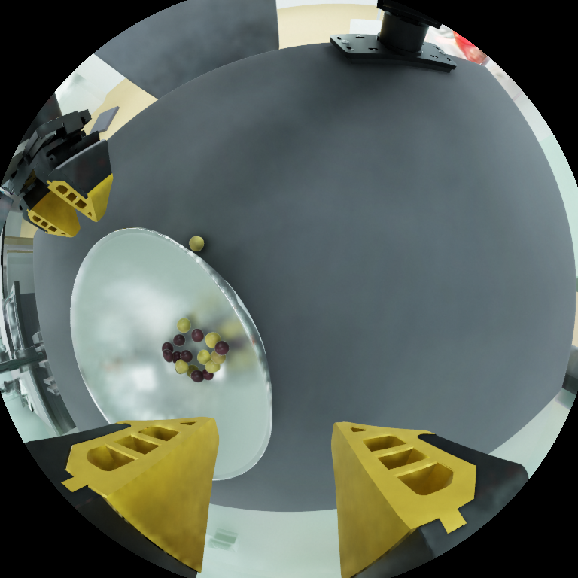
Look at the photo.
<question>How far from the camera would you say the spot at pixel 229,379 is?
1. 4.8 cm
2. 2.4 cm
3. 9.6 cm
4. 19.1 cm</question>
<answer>4</answer>
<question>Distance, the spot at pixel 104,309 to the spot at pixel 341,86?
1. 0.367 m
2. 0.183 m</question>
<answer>1</answer>
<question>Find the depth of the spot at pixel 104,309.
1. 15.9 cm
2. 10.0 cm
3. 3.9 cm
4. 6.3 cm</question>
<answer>1</answer>
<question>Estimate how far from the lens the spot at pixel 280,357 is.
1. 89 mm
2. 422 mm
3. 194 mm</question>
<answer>3</answer>
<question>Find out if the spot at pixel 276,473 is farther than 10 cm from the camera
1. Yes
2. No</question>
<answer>1</answer>
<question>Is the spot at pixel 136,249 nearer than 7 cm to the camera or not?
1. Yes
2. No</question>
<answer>2</answer>
